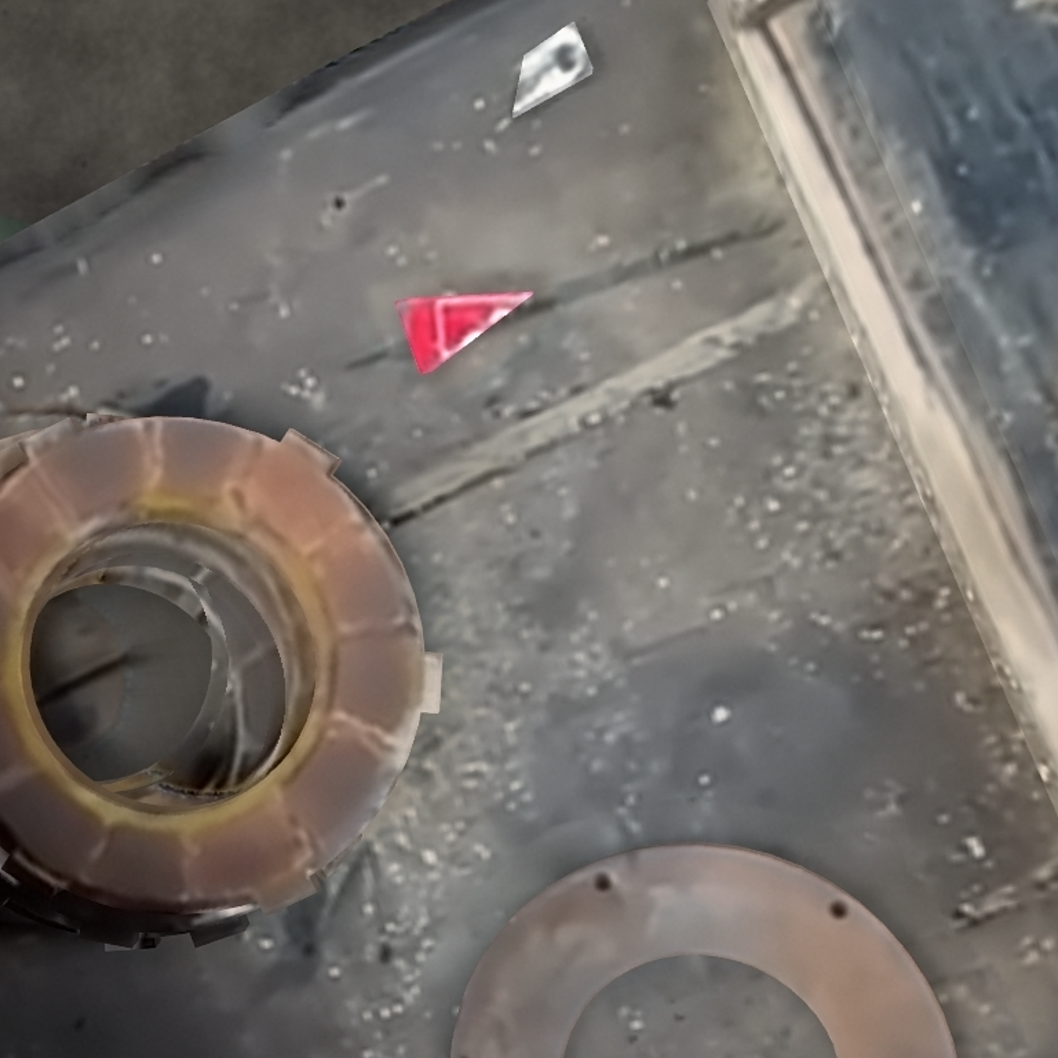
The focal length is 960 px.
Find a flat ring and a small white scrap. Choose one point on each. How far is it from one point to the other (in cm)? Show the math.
Flat ring: pixel (883, 988), depth ≈ 20.3 cm
Small white scrap: pixel (557, 68), depth ≈ 20.1 cm
Offset across the image ≈ 20.6 cm
Depth offset = 20.3 - 20.1 = 0.2 cm
Distance = √(offset across the image² + depth offset²) = √(20.6² + 0.2²) = 20.6 cm
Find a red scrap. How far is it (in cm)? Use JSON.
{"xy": [448, 327], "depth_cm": 20.4}
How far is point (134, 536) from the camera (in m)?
0.190
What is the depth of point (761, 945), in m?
0.204
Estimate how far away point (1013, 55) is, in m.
0.183
